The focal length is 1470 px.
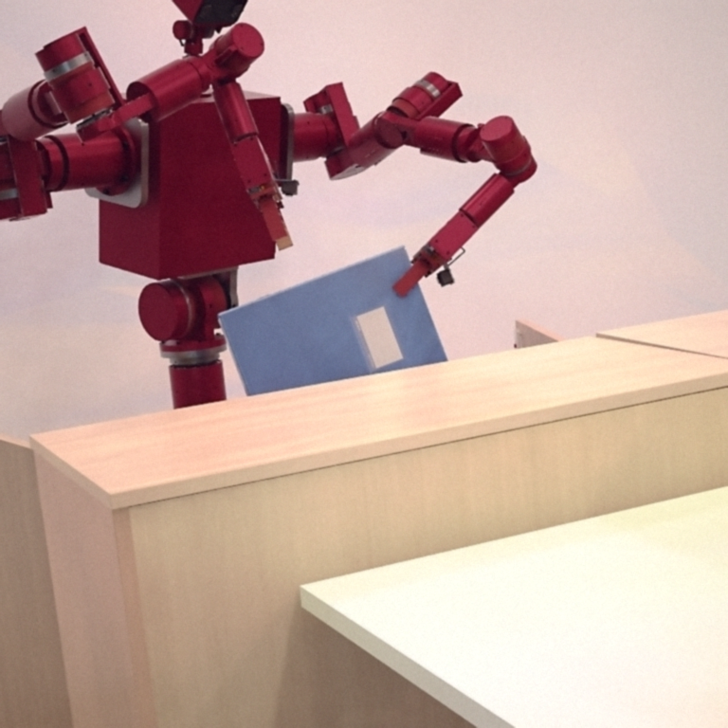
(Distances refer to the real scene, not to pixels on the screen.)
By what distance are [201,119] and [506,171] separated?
21.28 inches

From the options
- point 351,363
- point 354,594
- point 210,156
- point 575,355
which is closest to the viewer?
point 354,594

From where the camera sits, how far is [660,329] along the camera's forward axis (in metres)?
2.270

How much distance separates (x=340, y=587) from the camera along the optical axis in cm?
165.9

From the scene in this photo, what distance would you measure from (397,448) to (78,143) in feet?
3.128

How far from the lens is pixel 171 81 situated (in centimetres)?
211.3

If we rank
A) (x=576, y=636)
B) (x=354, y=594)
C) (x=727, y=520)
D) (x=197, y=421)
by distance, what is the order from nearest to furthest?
(x=576, y=636) < (x=354, y=594) < (x=727, y=520) < (x=197, y=421)

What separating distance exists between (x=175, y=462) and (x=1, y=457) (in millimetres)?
466

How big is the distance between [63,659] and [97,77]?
799 millimetres

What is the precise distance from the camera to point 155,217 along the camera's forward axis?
98.14 inches

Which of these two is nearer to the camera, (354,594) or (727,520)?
(354,594)

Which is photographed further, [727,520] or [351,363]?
[351,363]

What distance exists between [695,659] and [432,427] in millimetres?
494

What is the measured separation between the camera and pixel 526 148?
2336 millimetres

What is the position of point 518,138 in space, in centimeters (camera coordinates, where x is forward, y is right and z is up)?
(232.3, 24.6, 35.7)

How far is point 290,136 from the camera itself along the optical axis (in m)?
2.684

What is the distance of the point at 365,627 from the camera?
59.86 inches

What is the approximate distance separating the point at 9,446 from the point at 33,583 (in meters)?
0.194

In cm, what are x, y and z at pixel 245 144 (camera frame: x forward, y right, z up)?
(218.0, -17.6, 32.6)

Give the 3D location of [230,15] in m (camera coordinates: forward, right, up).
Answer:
(2.525, -0.229, 0.600)

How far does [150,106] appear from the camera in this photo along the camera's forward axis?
6.863 feet

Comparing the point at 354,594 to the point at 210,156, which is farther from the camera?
the point at 210,156

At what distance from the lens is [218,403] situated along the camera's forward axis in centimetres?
204.1
